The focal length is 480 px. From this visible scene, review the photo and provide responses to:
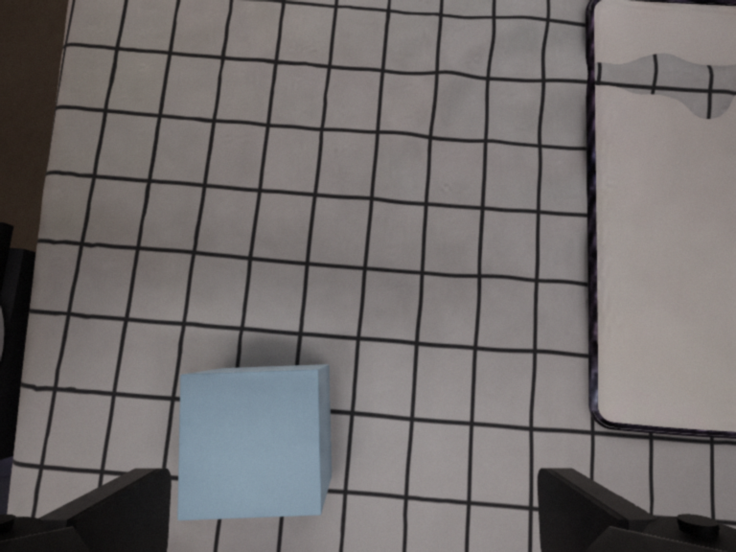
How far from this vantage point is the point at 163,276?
31.8 centimetres

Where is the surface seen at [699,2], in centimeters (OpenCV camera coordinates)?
(23.7, -19.6, 34.3)

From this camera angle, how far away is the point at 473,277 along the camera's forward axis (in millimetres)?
316

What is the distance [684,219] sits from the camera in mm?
321

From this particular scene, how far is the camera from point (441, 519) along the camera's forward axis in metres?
0.297

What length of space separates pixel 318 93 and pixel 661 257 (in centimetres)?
25.8

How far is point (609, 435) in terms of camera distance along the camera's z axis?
0.304 meters

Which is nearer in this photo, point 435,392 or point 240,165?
point 435,392

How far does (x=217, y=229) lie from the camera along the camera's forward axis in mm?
323

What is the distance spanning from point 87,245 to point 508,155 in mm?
292

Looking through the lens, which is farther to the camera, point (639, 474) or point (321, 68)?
point (321, 68)

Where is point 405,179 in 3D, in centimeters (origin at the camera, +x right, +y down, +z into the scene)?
(2.6, -6.6, 33.0)

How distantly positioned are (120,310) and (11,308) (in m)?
0.073

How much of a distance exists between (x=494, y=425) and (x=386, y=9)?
300mm

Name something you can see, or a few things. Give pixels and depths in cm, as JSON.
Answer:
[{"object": "light blue cube", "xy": [266, 416], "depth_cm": 23.8}]

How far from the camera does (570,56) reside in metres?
0.341

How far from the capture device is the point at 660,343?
1.015 ft

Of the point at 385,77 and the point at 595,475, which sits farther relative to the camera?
the point at 385,77
